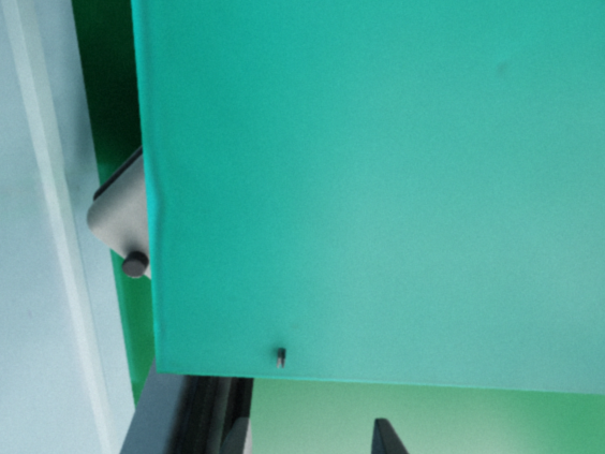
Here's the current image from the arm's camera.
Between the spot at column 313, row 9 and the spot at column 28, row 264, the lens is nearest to the spot at column 313, row 9.
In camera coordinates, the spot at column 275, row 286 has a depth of 173 mm.
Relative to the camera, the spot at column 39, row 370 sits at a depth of 774 mm.
